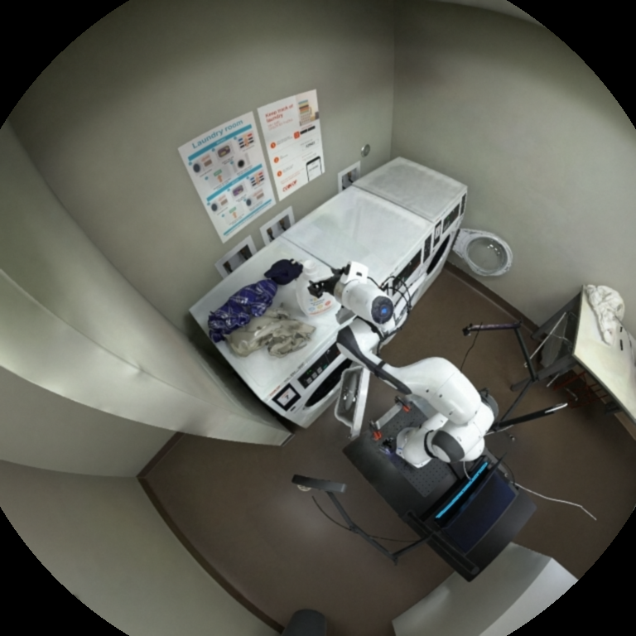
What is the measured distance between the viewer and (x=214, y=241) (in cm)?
123.9

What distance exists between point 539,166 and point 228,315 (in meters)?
2.23

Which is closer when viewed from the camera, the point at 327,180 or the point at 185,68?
the point at 185,68

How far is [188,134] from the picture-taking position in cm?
77.0

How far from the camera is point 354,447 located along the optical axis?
3.911 ft

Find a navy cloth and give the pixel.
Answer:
(291,267)

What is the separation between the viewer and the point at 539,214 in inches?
52.78

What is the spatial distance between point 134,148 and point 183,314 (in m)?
0.94

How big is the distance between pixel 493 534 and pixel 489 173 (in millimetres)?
2465

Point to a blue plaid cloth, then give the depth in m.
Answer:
[239,317], 1.020 m

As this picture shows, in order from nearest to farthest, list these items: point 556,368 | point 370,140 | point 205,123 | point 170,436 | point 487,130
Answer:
point 205,123, point 487,130, point 556,368, point 370,140, point 170,436

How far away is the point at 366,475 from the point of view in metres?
1.11

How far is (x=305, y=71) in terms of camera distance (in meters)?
0.91

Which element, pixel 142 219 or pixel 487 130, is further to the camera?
pixel 487 130

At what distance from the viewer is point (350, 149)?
159.9 cm

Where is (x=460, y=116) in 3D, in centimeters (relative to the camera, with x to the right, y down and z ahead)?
(106.7, -151.5, 127.6)

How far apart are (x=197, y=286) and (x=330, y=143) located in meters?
1.24

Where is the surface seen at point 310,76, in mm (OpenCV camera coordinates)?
(-43, -1320, 949)

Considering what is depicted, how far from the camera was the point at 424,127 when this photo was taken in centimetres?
157.0

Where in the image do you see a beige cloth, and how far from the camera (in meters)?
(259,329), 1.046 meters
